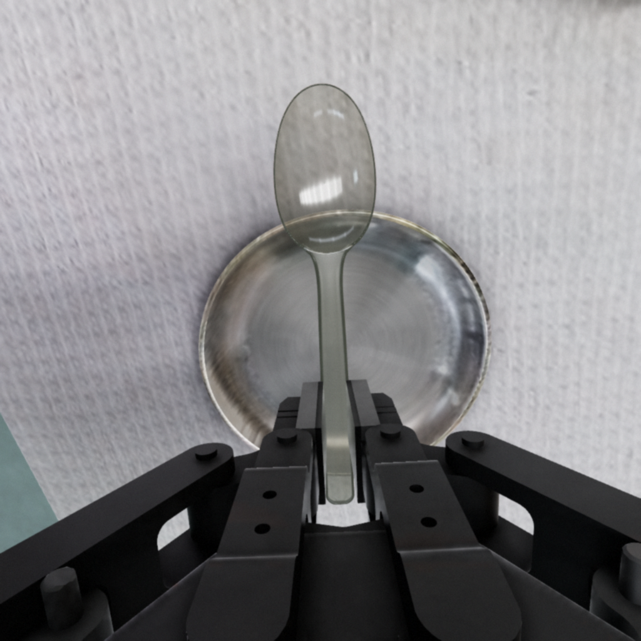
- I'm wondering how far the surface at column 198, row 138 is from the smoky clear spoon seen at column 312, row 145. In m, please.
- 0.09 meters
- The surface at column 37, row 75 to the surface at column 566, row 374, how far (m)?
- 0.28 meters
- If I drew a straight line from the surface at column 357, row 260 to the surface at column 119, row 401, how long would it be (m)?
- 0.15 meters
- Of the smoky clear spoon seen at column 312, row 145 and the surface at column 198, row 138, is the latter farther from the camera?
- Yes
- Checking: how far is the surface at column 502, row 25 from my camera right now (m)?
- 0.19 meters
